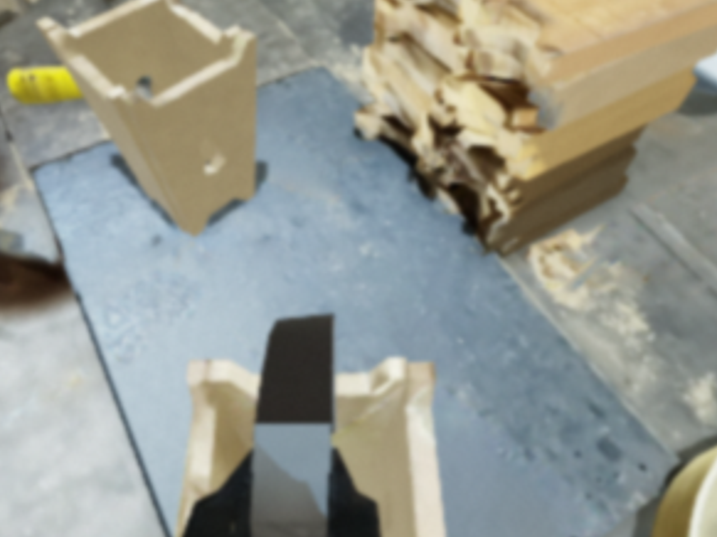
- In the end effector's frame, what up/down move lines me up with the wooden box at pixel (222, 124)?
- Move the gripper 8.7 cm up.
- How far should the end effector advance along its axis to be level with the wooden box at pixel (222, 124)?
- 29.3 cm or so.
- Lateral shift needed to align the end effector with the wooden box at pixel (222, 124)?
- From here, 7.4 cm left.
